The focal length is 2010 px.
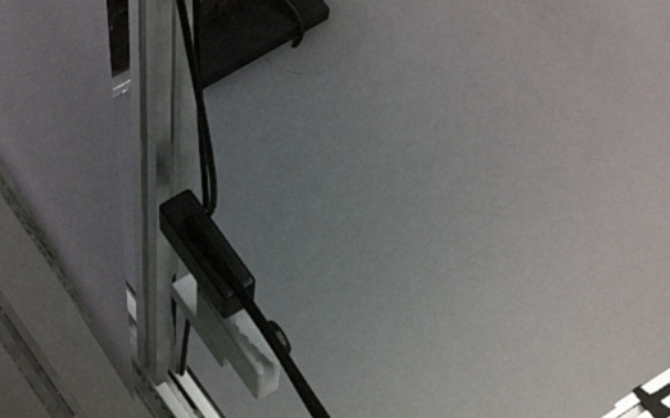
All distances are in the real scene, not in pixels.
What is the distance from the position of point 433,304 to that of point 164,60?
0.577 m

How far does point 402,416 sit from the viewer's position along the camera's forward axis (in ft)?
5.301

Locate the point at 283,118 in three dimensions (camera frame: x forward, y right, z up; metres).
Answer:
(1.724, -0.045, 0.078)

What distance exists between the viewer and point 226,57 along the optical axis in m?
1.724

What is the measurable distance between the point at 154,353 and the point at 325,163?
25.7cm

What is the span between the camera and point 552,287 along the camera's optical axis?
5.488 ft

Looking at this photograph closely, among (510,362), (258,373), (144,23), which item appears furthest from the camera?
(510,362)

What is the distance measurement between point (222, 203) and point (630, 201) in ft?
1.139

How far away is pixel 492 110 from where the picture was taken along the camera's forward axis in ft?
5.711

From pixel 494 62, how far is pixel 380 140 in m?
0.129

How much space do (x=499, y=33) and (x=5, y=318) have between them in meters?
0.784

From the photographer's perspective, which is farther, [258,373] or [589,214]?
[589,214]

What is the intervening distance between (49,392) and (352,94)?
2.228 ft

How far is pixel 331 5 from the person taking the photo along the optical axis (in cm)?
177.4

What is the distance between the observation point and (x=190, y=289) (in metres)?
1.336

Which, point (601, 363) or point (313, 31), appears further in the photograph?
point (313, 31)

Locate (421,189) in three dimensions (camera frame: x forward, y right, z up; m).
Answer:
(1.704, 0.073, 0.017)

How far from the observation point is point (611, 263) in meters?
1.686

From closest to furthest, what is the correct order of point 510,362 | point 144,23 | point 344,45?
point 144,23 → point 510,362 → point 344,45

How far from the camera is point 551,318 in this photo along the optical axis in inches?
65.39

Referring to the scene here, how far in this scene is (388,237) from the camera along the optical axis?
1.682 meters

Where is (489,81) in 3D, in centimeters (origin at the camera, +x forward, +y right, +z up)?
(175.3, 13.5, 11.1)

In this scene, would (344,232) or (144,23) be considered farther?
(344,232)
